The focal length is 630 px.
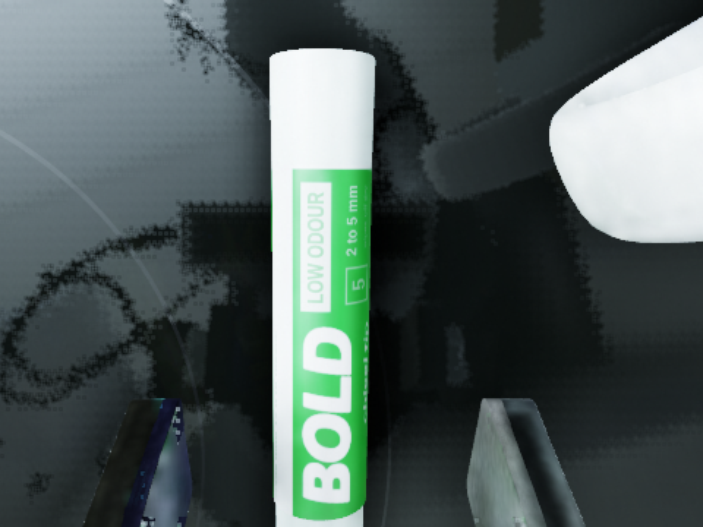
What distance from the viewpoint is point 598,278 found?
129 mm

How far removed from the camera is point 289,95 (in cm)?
10.4

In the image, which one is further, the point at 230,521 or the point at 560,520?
the point at 230,521

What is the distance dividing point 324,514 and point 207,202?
0.063 metres

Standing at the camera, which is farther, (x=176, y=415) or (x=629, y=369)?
(x=629, y=369)

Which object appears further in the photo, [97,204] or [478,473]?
[97,204]

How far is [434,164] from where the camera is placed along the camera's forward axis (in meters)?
0.124

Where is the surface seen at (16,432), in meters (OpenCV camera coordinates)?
(-0.070, 0.035, 0.128)

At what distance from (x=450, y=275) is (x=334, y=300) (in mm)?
30

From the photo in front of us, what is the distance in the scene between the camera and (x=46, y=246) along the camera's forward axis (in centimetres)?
12.2

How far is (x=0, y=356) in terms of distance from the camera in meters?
0.125

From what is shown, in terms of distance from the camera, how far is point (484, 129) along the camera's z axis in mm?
123

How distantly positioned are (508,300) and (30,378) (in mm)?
99

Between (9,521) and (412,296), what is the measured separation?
98 mm

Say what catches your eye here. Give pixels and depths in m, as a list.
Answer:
- green marker (334, 148): 0.104 m

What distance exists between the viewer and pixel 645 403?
133 mm

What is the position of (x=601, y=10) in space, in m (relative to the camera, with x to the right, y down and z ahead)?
(0.047, -0.048, 0.121)

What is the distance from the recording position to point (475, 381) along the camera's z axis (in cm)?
13.1
